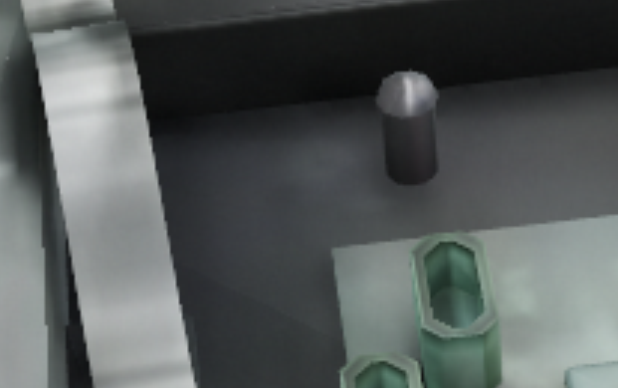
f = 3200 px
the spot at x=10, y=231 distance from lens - 32 centimeters
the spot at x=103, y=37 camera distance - 32 centimeters
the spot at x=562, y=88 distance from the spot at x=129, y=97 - 6 centimeters
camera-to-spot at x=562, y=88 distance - 35 centimeters
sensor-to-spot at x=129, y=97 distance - 32 centimeters
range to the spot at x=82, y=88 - 32 centimeters
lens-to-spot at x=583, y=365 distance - 31 centimeters
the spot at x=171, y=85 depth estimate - 35 centimeters
